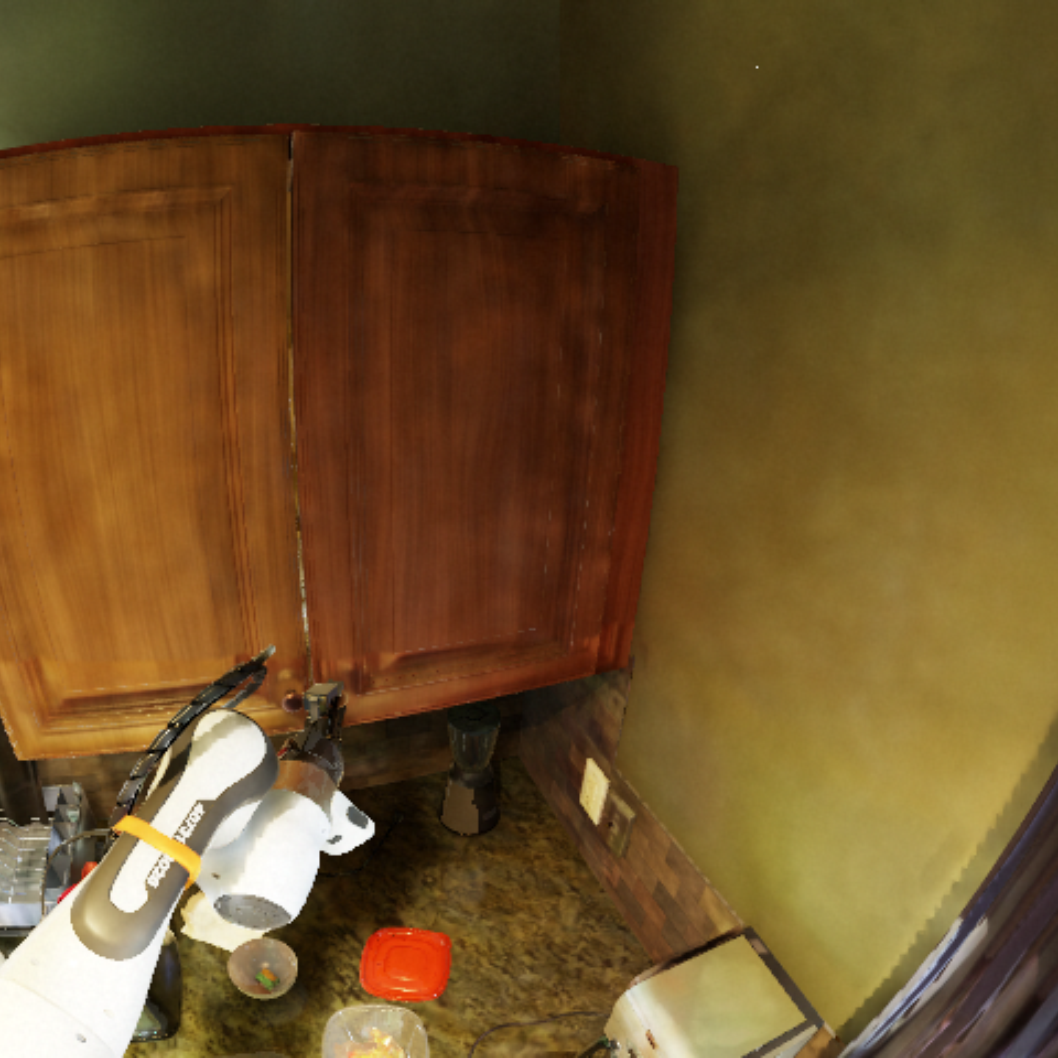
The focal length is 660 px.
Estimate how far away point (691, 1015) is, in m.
0.591
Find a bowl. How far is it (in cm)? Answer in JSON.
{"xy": [281, 959], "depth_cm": 96.9}
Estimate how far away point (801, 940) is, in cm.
66.0
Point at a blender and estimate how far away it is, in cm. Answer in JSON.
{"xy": [479, 807], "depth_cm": 129.2}
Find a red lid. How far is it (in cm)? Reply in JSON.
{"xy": [404, 951], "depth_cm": 101.9}
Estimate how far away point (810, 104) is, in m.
0.542
